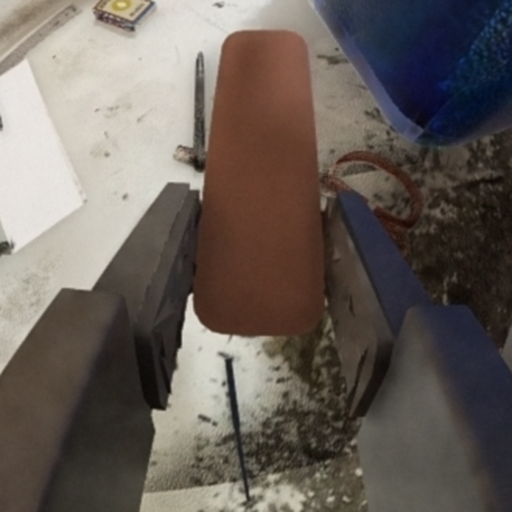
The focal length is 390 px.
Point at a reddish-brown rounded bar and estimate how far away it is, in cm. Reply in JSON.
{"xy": [257, 154], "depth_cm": 7.6}
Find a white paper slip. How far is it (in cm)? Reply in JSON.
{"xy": [24, 167], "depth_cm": 28.7}
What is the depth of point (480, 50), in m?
0.17
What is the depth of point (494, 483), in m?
0.02
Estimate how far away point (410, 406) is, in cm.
3.3
